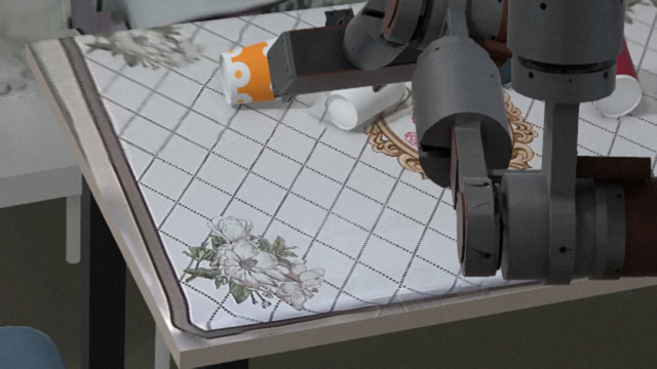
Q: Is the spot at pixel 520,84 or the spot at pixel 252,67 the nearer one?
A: The spot at pixel 520,84.
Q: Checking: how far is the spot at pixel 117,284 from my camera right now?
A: Roughly 3.02 m.
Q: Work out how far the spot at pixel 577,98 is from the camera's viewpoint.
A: Roughly 1.56 m.
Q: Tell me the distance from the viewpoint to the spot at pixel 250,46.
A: Roughly 2.80 m.
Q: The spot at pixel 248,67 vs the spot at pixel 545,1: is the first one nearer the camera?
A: No.
